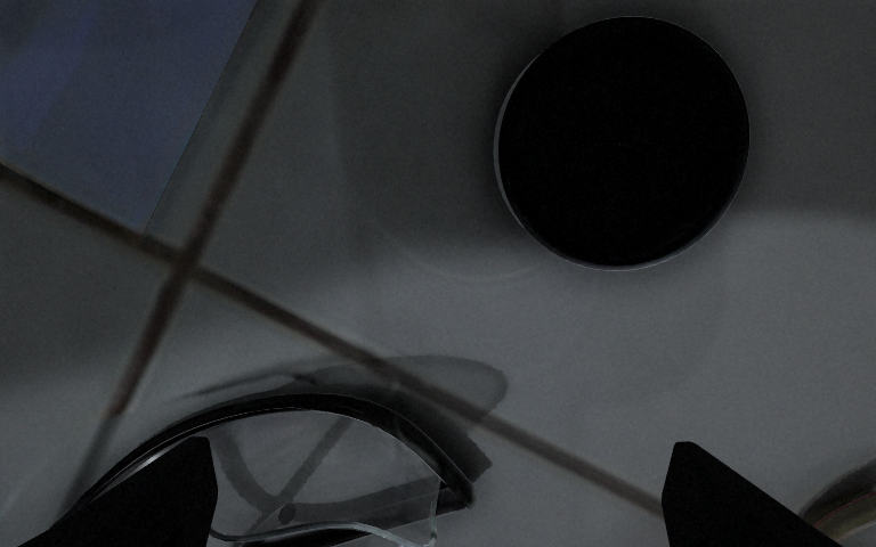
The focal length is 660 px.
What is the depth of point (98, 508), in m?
0.085
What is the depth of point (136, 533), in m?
0.087
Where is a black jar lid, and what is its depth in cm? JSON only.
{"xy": [591, 138], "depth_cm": 18.3}
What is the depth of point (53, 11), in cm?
17.7
